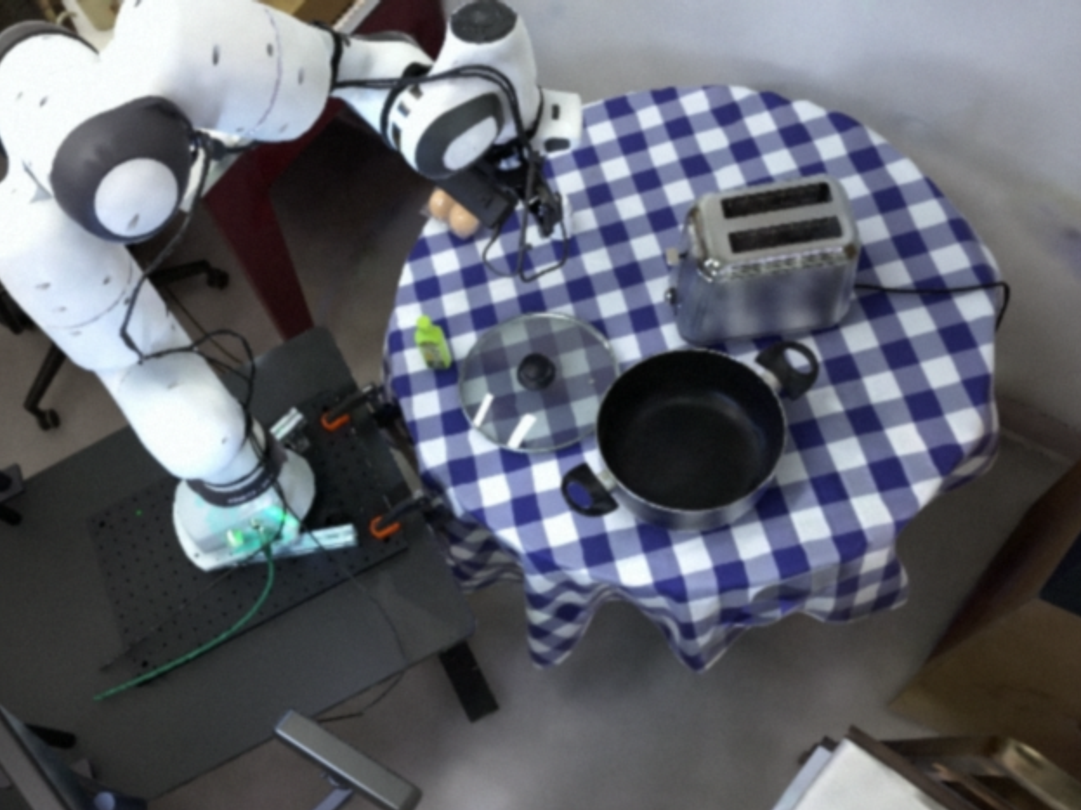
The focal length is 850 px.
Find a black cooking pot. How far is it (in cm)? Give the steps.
Pixel: (724, 444)
Edges: (609, 388), (775, 471)
Apparent size = √((775 − 609)² + (471 − 388)²) = 186 px
Physical size ≈ 25.2 cm
Depth = focal length × physical size / apparent size = 850 × 25.2 / 186 = 115.2 cm
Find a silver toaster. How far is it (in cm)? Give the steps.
Pixel: (722, 273)
Edges: (669, 273), (860, 245)
Apparent size = √((860 − 669)² + (273 − 245)²) = 193 px
Physical size ≈ 25.7 cm
Depth = focal length × physical size / apparent size = 850 × 25.7 / 193 = 113.2 cm
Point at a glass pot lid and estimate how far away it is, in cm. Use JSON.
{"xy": [512, 366], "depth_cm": 131.6}
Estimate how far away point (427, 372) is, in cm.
137.9
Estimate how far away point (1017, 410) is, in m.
1.81
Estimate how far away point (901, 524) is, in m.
1.14
